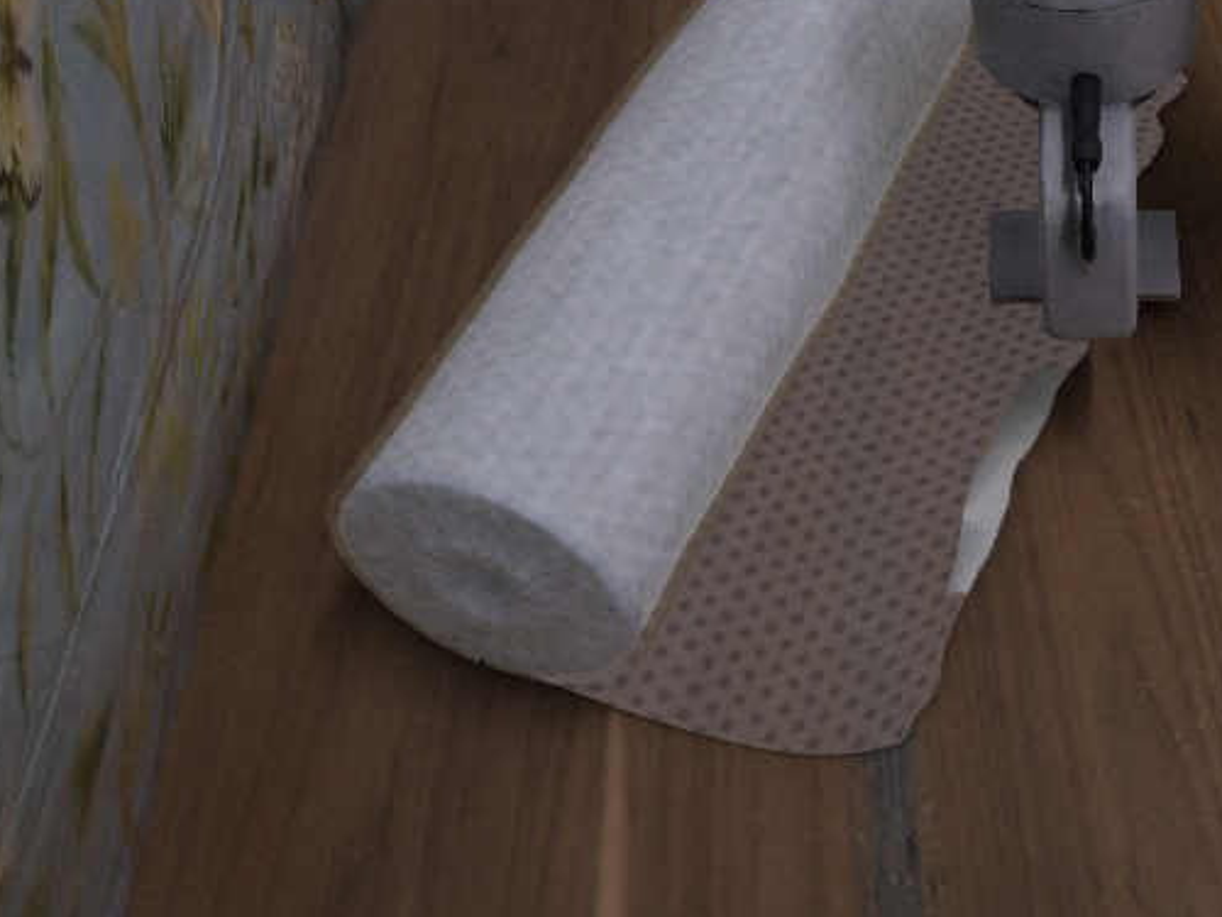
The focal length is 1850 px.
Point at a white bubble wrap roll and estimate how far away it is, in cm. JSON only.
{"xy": [536, 475], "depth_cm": 62.0}
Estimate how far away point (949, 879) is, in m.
0.62
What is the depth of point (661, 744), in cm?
67.0
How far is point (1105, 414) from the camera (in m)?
0.77
